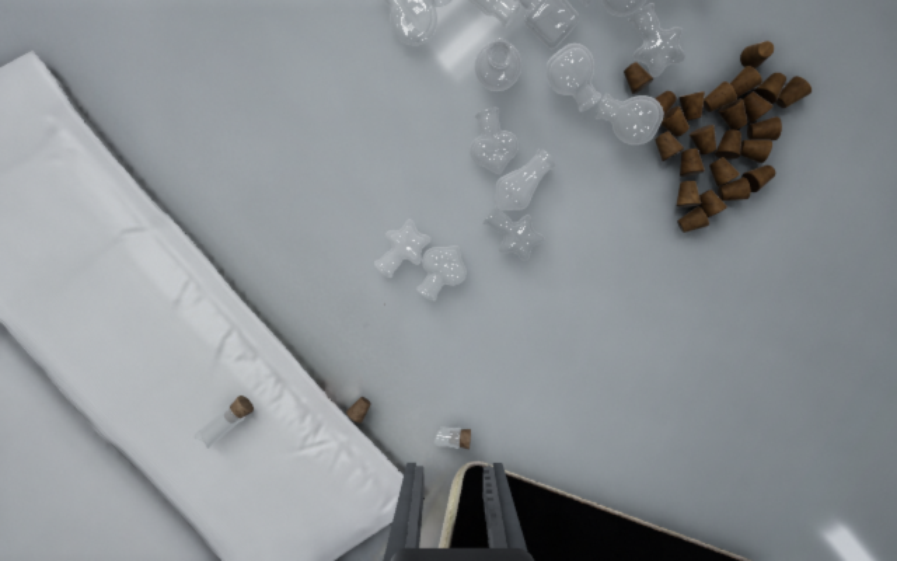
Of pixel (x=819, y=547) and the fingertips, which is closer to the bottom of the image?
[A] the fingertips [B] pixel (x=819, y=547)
[B] pixel (x=819, y=547)
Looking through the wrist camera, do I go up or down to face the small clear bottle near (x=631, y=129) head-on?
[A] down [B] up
[B] up
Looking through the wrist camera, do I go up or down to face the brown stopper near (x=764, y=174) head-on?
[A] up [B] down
[A] up
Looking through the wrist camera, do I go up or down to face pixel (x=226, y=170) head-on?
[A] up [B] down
[A] up
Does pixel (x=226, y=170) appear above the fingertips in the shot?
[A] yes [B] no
[A] yes
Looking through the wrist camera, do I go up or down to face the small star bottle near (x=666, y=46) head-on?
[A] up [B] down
[A] up
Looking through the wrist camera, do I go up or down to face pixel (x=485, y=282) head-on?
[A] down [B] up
[B] up
